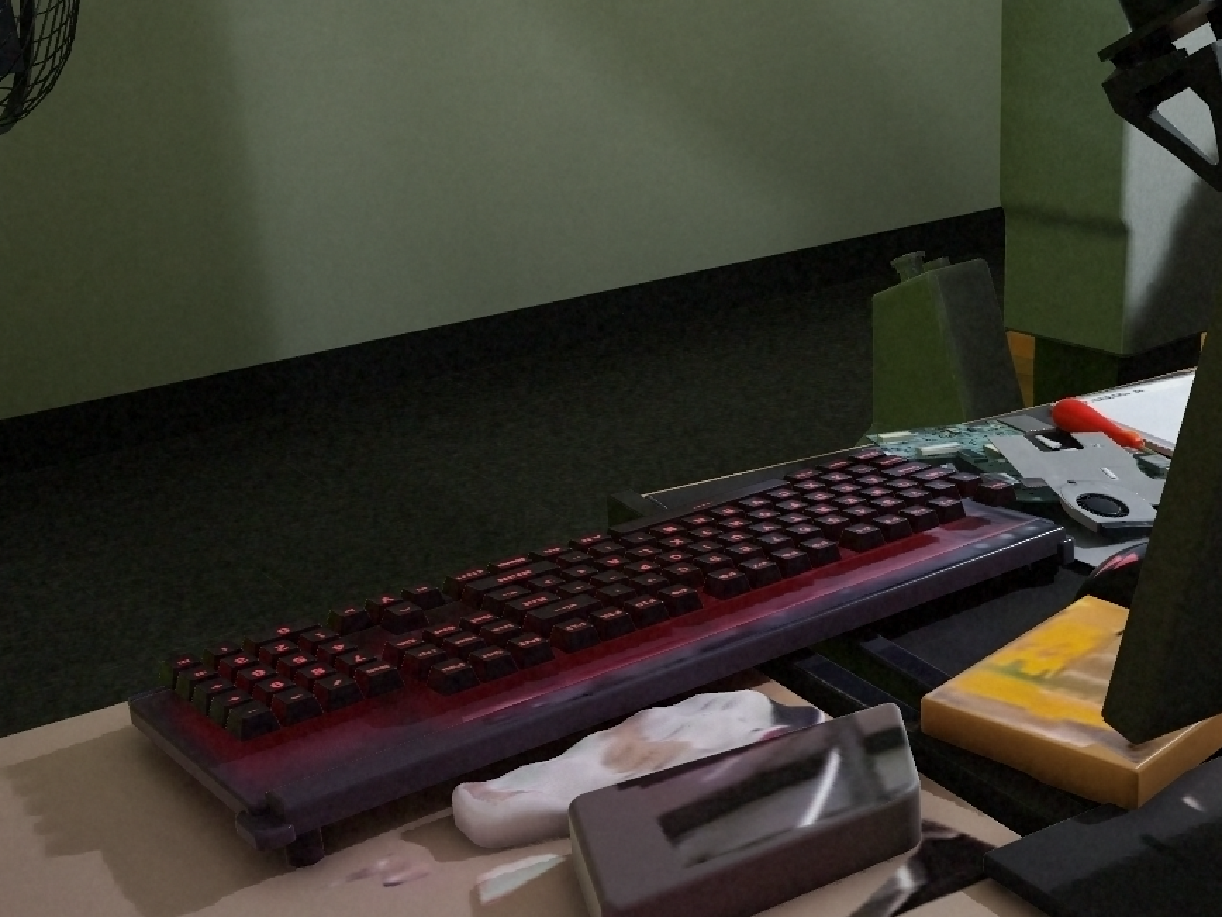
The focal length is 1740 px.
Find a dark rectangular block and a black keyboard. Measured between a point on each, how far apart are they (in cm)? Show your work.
Dark rectangular block: at (638, 893), depth: about 60.7 cm
Black keyboard: at (301, 696), depth: about 72.6 cm
Offset in the image plane: about 15.8 cm
Depth offset = 72.6 - 60.7 = 11.9 cm
Distance = sqrt(offset in the image plane^2 + depth offset^2) = sqrt(15.8^2 + 11.9^2) = 19.8 cm
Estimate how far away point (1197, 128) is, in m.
1.568
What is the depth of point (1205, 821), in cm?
67.2
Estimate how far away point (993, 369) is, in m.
1.855
